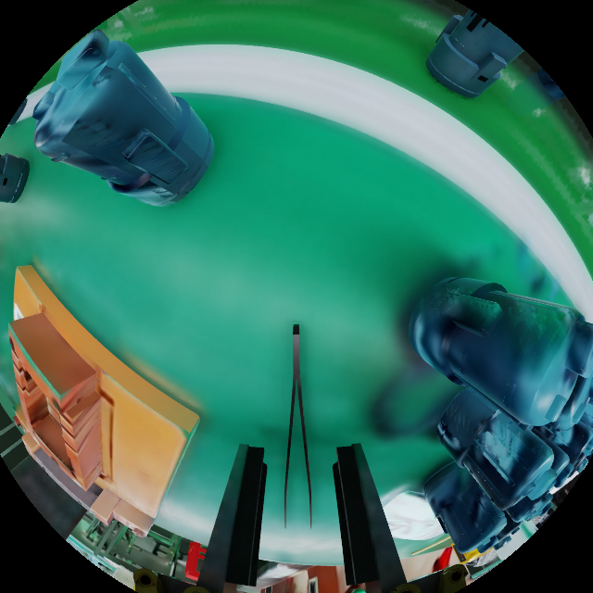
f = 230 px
fingers-to-spot at pixel (418,333) vertical offset, gripper frame ... 65 mm up
gripper tip distance to the black tweezers seen at (296,375) ... 47 mm
measured fingertip distance to the spot at pixel (419,301) ... 96 mm
